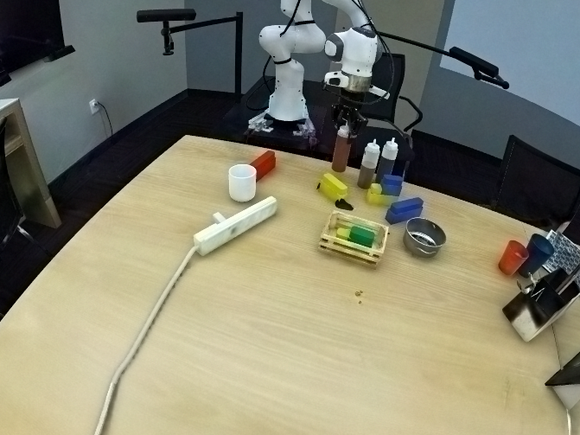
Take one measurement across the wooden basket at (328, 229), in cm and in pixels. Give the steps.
Real size ~ 15.8 cm
Edge pixels: (323, 229), (384, 249)
Apparent size = sqrt((384 - 323)**2 + (249 - 229)**2) = 64 px
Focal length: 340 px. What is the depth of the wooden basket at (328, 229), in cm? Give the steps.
Distance = focal length * real size / apparent size = 340 * 15.8 / 64 = 83.9 cm
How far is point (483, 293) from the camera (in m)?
0.80
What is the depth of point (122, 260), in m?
0.79
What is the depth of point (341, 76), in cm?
82.7
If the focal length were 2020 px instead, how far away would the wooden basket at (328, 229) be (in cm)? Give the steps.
Distance = focal length * real size / apparent size = 2020 * 15.8 / 64 = 498.7 cm
